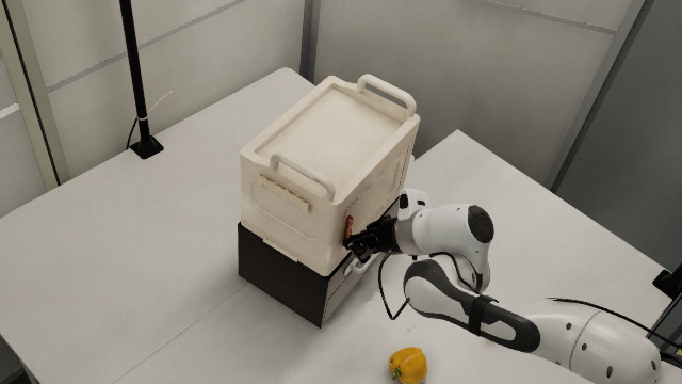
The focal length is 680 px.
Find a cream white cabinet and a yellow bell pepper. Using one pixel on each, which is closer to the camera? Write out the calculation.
Cream white cabinet: at (320, 202), depth ≈ 133.9 cm
Yellow bell pepper: at (409, 369), depth ≈ 153.5 cm
Compare the depths: 133.9 < 153.5
Answer: cream white cabinet
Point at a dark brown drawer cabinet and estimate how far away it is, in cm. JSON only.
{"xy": [263, 259], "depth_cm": 160.8}
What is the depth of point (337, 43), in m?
2.392
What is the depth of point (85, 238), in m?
1.763
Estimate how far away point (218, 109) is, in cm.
214.9
